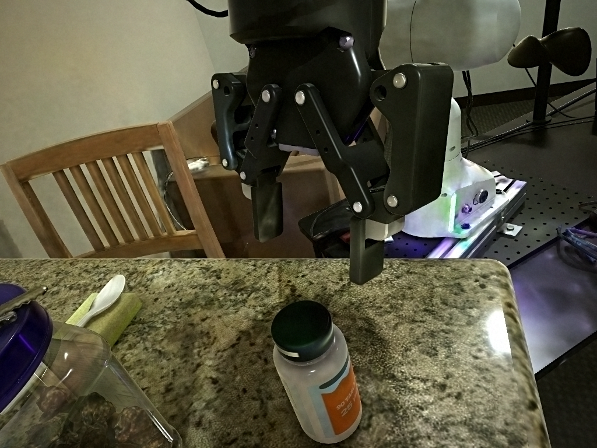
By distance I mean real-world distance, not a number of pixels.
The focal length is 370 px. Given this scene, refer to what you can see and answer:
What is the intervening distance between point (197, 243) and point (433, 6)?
81.2 centimetres

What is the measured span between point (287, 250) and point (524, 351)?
51.24 inches

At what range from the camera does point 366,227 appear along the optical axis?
0.590 feet

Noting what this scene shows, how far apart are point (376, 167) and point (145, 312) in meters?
0.37

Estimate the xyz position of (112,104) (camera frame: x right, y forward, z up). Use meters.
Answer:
(-0.703, 1.415, 0.450)

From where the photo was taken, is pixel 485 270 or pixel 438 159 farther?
pixel 485 270

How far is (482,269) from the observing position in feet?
1.25

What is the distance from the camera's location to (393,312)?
1.189ft

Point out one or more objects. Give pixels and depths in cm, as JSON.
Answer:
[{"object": "wooden chair", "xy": [48, 163], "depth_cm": 98.2}]

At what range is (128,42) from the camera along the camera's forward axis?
1502mm

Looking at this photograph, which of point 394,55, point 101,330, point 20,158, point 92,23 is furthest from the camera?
point 92,23

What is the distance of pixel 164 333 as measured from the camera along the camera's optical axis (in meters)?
0.41

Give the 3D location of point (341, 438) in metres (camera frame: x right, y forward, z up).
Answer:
(0.031, 0.271, -0.155)

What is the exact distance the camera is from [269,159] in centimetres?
22.4

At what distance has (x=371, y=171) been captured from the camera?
17.7 centimetres

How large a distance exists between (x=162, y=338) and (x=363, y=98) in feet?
1.15

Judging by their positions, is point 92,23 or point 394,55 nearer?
point 394,55

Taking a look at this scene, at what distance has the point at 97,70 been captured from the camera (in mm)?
1357
